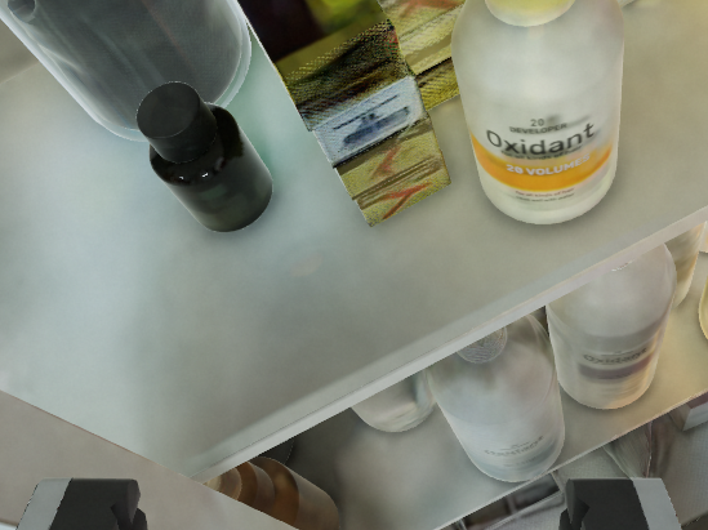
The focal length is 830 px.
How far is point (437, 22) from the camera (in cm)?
38.4
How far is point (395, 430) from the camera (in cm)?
74.0
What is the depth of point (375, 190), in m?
0.389
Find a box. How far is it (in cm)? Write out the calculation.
Location: (348, 128)
Edges: (322, 150), (419, 86)
Size in the image = √((419 − 322)² + (150 − 86)²) = 116 px
Actual size ≈ 4.8 cm
Distance = focal length × actual size / size in the image = 830 × 4.8 / 116 = 34.3 cm
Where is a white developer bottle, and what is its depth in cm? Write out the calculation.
Location: (526, 431)
Edges: (456, 434), (558, 381)
Size in the image = √((558 − 456)² + (434 − 381)²) = 115 px
Actual size ≈ 8.4 cm
Distance = focal length × actual size / size in the image = 830 × 8.4 / 115 = 60.6 cm
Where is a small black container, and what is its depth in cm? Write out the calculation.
Location: (241, 197)
Edges: (178, 199), (252, 146)
Size in the image = √((252 − 178)² + (199 − 146)²) = 91 px
Actual size ≈ 4.4 cm
Distance = focal length × actual size / size in the image = 830 × 4.4 / 91 = 40.1 cm
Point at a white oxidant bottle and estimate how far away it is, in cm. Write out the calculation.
Location: (528, 96)
Edges: (464, 111), (621, 83)
Size in the image = √((621 − 464)² + (111 − 83)²) = 159 px
Actual size ≈ 6.2 cm
Distance = focal length × actual size / size in the image = 830 × 6.2 / 159 = 32.4 cm
